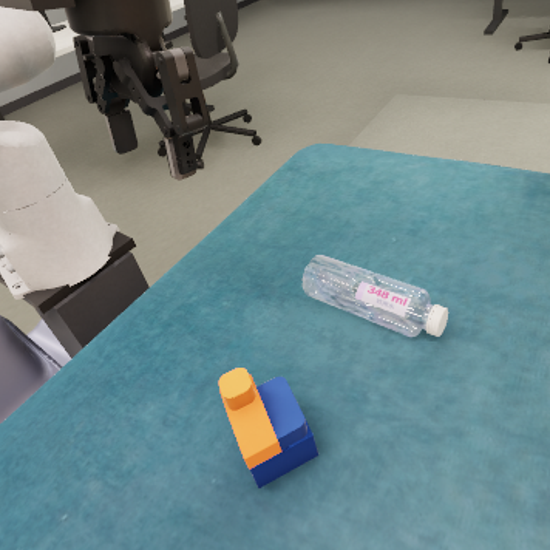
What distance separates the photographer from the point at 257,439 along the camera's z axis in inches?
16.98

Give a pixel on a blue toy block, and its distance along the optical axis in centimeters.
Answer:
(292, 448), 44.7 centimeters

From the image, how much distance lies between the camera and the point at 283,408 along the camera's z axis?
1.479 ft

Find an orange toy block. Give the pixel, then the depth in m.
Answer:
[246, 404], 0.438 m

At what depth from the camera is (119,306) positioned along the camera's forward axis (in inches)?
31.80

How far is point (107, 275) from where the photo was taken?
30.16 inches

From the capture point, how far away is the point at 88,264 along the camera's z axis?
0.738 metres

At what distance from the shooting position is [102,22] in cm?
30.0

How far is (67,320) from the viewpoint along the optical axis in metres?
0.742

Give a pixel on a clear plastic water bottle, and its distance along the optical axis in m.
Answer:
(368,302), 0.535 m

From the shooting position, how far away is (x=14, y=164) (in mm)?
613
